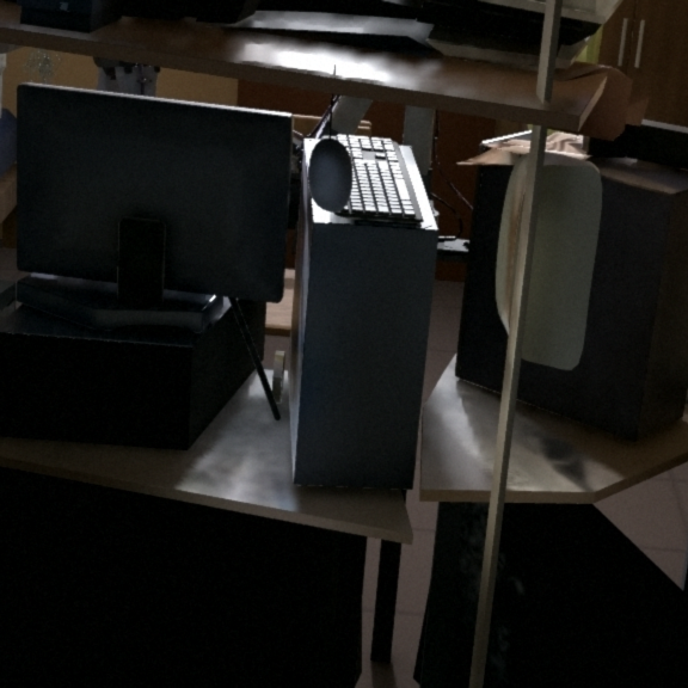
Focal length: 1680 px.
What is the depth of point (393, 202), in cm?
247.8
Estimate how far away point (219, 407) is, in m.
2.821
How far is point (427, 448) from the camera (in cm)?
264.0
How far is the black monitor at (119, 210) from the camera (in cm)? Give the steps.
Real size ≈ 43.6 cm
Edges: (16, 204), (287, 221)
Apparent size = √((287 − 16)² + (221 − 204)²) = 272 px
Depth = focal length × real size / apparent size = 1680 × 43.6 / 272 = 269.3 cm
